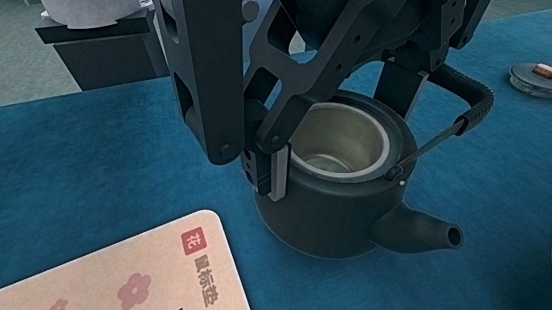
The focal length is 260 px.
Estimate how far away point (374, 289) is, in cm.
16.2
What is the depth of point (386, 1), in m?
0.065
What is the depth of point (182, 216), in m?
0.200
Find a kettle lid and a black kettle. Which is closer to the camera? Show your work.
Kettle lid: pixel (526, 79), depth: about 29.8 cm
Black kettle: pixel (333, 223), depth: about 12.1 cm
Comparison: 12.1 < 29.8
Closer to the camera: black kettle
